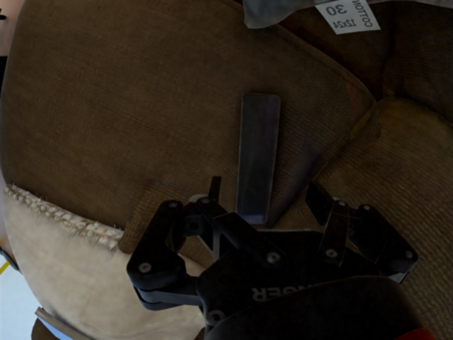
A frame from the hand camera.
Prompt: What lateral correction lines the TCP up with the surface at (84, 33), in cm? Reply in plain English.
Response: That's 20.6 centimetres to the left.

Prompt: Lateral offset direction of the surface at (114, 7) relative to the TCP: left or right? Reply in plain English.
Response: Should be left.

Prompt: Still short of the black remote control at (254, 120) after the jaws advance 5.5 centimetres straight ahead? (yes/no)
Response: No.

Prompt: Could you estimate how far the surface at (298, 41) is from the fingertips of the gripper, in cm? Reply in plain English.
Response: My estimate: 17.0 centimetres.

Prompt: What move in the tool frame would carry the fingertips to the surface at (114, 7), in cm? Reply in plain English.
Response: The fingertips will meet the surface at (114, 7) after a gripper-frame move of 16.2 centimetres to the left, 19.1 centimetres up and 4.9 centimetres forward.

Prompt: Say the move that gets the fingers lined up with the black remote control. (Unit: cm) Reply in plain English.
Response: 0.7 centimetres to the left and 4.9 centimetres up, roughly.

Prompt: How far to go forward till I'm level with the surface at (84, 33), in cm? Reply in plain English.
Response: About 4.9 centimetres along the axis.

